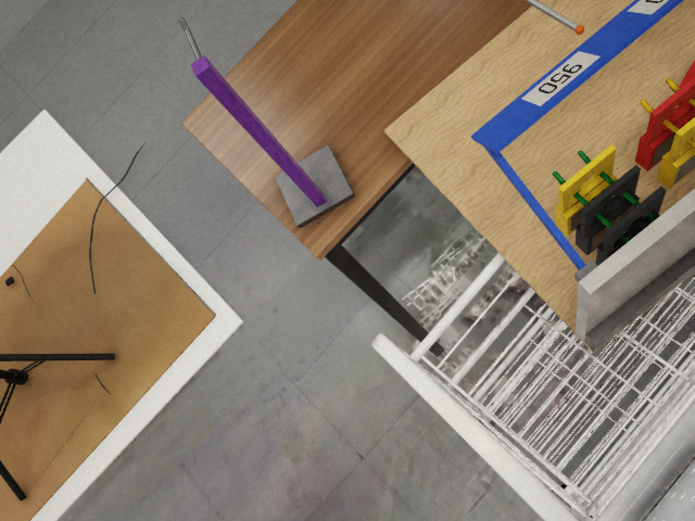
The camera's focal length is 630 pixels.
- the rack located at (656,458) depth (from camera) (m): 0.34
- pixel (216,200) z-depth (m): 2.07
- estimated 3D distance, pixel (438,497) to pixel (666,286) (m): 1.08
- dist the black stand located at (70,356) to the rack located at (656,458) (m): 1.87
